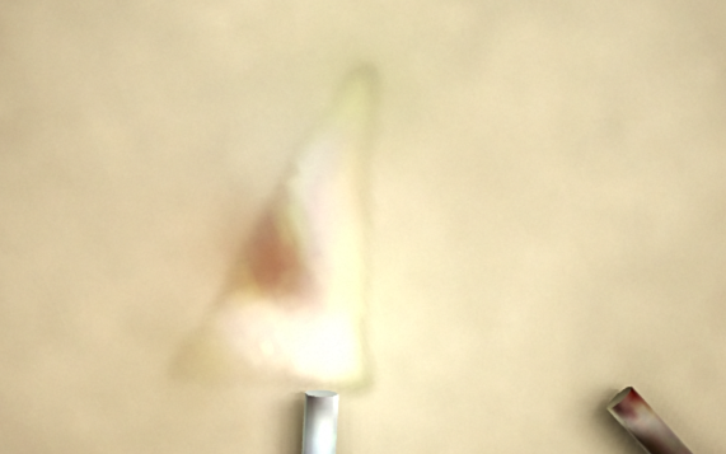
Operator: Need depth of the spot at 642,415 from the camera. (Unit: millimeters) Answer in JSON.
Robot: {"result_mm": 220}
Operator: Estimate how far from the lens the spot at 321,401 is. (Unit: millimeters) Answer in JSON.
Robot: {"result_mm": 221}
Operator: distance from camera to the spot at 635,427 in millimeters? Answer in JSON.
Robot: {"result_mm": 220}
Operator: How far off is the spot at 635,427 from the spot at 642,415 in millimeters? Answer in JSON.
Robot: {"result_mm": 2}
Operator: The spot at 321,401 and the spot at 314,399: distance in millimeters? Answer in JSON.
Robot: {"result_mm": 1}
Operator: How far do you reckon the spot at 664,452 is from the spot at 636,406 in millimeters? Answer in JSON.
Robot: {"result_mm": 7}
